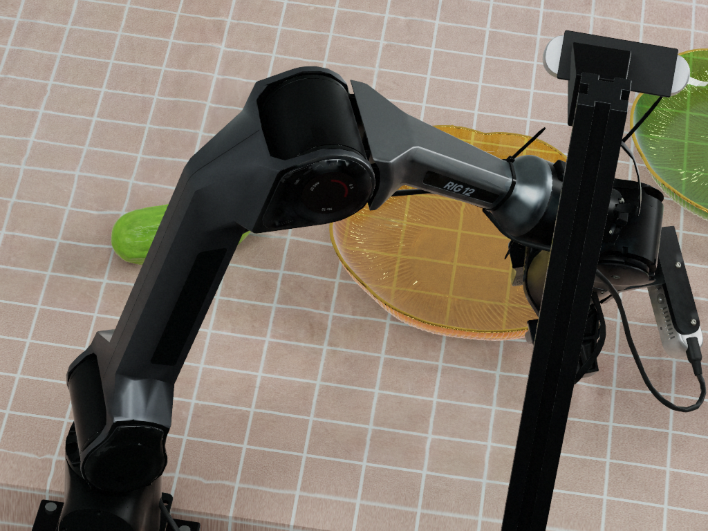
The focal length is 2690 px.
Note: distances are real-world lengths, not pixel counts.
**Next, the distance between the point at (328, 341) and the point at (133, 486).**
Somewhere around 0.32 meters.

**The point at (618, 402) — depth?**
That's 2.17 meters.

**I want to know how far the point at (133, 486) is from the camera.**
Close to 1.93 meters.

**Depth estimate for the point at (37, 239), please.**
Roughly 2.26 meters.

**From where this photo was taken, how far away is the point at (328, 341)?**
About 2.20 meters from the camera.

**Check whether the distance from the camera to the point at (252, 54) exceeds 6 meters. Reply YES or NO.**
NO

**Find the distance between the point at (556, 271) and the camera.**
Estimated at 1.69 meters.

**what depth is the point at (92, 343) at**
The camera is 1.94 meters from the point at (92, 343).

